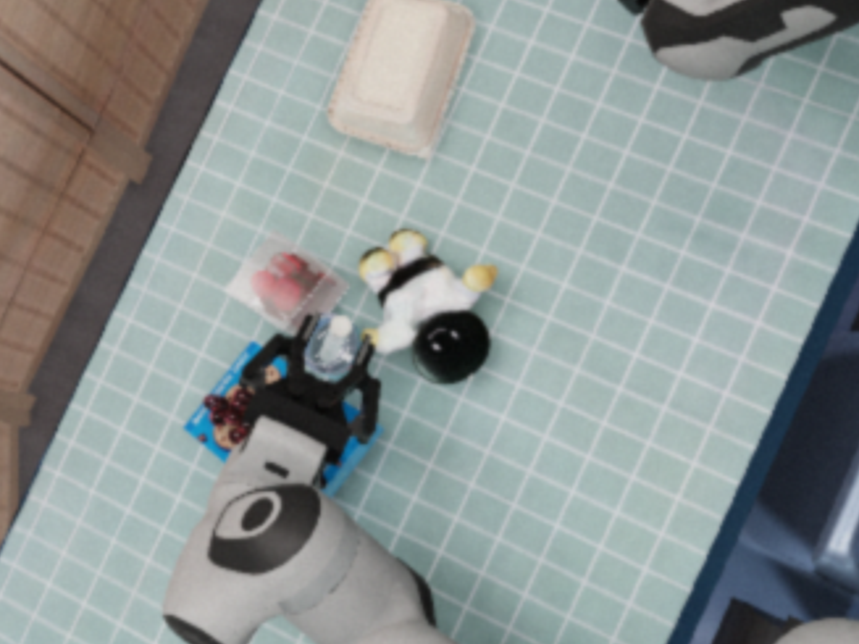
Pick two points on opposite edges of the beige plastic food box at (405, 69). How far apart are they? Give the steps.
Physical span ≈ 11.8 cm
Edge pixels: (352, 51), (451, 85)
Apparent span = √((451 - 352)² + (85 - 51)²) = 105 px
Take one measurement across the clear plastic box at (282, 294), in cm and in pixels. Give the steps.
Physical span ≈ 8.4 cm
Edge pixels: (264, 320), (310, 255)
Apparent span = √((310 - 264)² + (320 - 255)²) = 80 px
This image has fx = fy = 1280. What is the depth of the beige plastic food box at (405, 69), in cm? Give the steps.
Distance from the camera = focal length × physical span / apparent span = 1280 × 11.8 / 105 = 143.8 cm
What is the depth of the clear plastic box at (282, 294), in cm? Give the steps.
Distance from the camera = focal length × physical span / apparent span = 1280 × 8.4 / 80 = 134.4 cm
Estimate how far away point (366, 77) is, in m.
1.406
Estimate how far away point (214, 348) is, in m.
1.460
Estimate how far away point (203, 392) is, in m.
1.455
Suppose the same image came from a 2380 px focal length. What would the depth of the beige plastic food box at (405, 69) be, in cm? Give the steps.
Distance from the camera = focal length × physical span / apparent span = 2380 × 11.8 / 105 = 267.5 cm
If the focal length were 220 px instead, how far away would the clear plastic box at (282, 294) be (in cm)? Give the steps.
Distance from the camera = focal length × physical span / apparent span = 220 × 8.4 / 80 = 23.1 cm
